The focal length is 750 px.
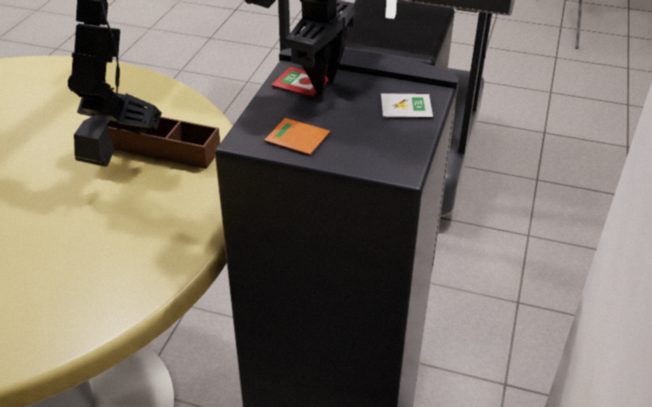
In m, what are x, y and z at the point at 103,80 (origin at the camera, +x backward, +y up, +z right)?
(-1.278, 0.208, -0.377)

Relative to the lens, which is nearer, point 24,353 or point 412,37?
point 24,353

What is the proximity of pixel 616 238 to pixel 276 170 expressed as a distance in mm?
452

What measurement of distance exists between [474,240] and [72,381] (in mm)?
1528

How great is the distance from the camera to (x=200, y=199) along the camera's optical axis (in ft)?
4.503

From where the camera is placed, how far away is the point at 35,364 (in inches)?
42.80

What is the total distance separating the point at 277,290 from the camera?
47.63 inches

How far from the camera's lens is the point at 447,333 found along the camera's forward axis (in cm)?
208.0

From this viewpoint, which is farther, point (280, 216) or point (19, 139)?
point (19, 139)

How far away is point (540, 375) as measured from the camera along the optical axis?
6.476 ft

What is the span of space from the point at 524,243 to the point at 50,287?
1571mm

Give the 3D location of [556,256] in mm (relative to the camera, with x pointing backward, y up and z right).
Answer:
(-2317, -163, 710)

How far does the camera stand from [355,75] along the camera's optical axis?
1223 millimetres

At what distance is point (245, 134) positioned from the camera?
109.3 centimetres

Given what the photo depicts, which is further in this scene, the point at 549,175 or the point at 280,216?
the point at 549,175

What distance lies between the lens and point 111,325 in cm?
114.4

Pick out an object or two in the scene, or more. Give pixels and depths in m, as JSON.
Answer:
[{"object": "orange sachet", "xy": [305, 144], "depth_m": 1.064}, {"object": "white sachet", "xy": [409, 108], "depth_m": 1.138}, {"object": "red sachet", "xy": [290, 80], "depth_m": 1.198}, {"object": "tall dark box", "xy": [287, 229], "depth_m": 1.116}]

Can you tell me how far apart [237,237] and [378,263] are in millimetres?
224
